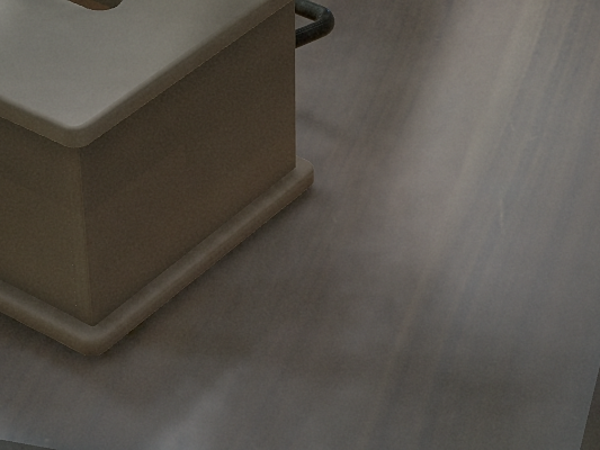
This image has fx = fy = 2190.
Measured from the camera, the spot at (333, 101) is 101 cm away.
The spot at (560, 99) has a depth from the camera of 101 cm.
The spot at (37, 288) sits 87 cm from the camera.
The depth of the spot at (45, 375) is 86 cm.
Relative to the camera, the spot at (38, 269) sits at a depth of 87 cm.
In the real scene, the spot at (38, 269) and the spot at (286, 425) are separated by 12 cm, point to point.
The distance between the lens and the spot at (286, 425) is 83 cm.
